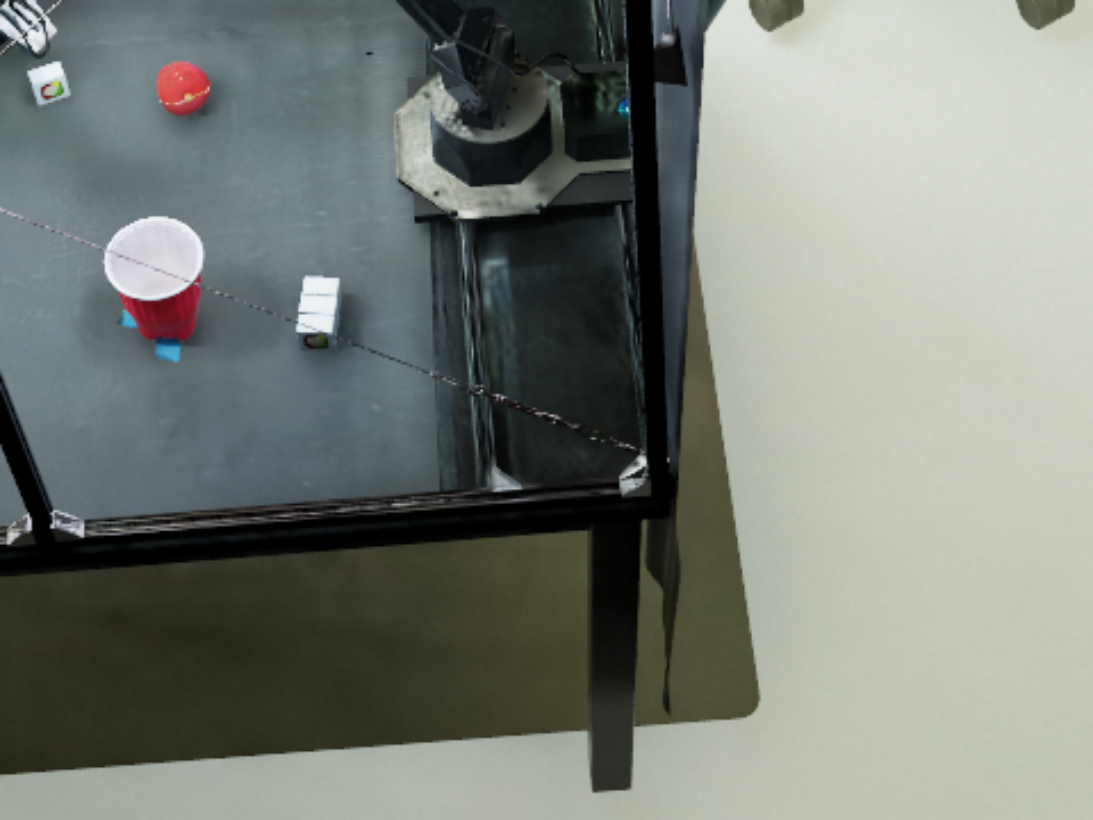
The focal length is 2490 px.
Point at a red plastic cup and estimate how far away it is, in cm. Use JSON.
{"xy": [149, 294], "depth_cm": 259.6}
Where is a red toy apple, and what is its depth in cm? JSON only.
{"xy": [174, 74], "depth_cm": 268.3}
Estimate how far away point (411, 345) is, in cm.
255.0
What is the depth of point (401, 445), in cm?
249.0
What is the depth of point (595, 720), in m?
2.903
